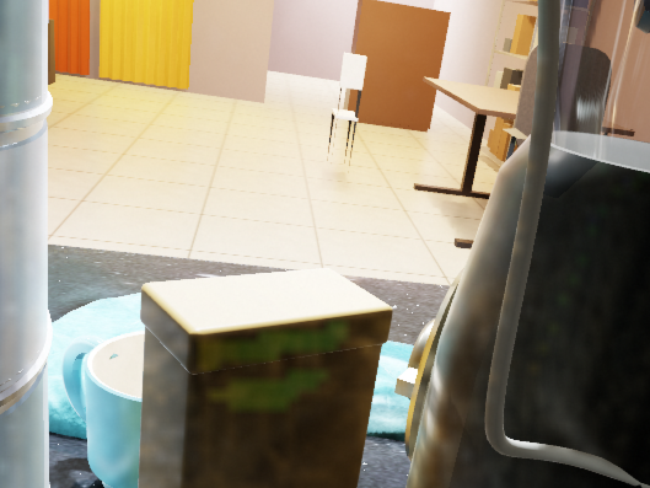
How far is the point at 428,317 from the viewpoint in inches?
28.97

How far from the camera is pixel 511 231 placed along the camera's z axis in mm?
283

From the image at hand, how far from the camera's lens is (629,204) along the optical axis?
257 millimetres

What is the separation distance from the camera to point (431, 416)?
1.035ft

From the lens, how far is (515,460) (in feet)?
0.935

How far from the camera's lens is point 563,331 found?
27.0 cm

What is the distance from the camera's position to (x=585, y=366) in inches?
10.51

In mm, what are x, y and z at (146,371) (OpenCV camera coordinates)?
(-72, 52, 307)

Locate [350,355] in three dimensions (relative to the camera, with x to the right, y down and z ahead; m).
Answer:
(0.011, 0.047, 0.309)

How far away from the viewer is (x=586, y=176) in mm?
267

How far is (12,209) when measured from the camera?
0.905ft

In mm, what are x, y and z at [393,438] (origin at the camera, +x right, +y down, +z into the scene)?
(48, 135, 508)
